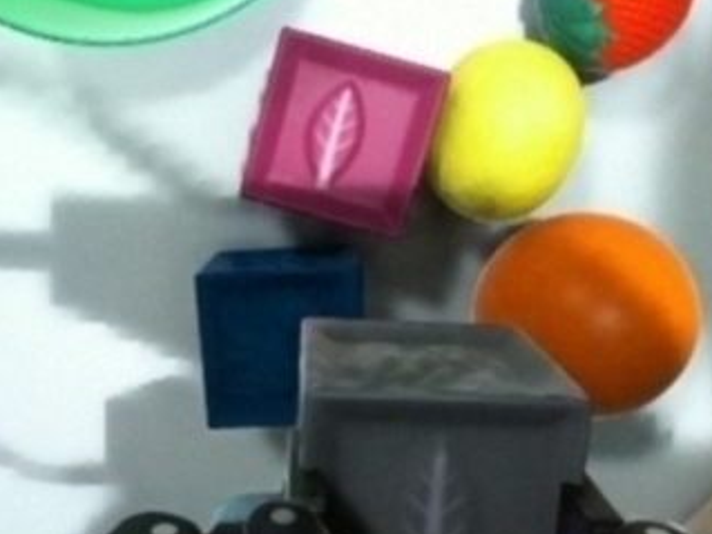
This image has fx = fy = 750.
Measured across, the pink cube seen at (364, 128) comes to 0.05m.
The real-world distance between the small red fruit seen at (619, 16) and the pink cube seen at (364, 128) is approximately 0.09m.
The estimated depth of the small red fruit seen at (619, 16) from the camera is 0.24m.
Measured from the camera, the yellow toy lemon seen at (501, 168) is 0.24m away.
